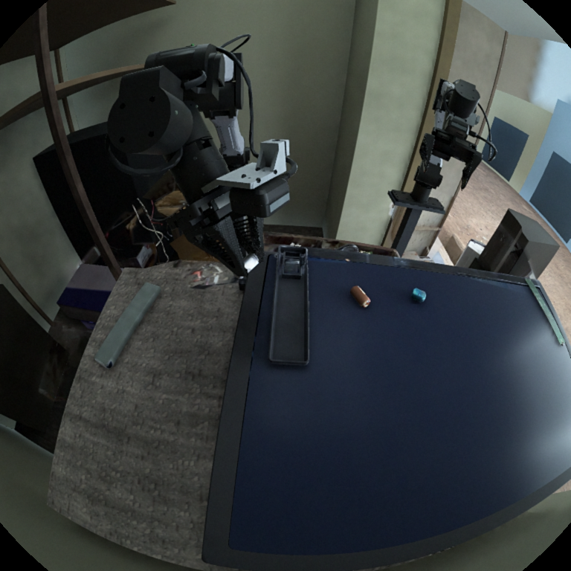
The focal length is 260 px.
depth to the long dark gray tray near (292, 345) ... 31.1 cm
point (424, 493) distance from lens ... 18.8 cm
distance camera to point (265, 473) ... 21.1 cm
range point (251, 395) to the long dark gray tray near (292, 345) ... 8.1 cm
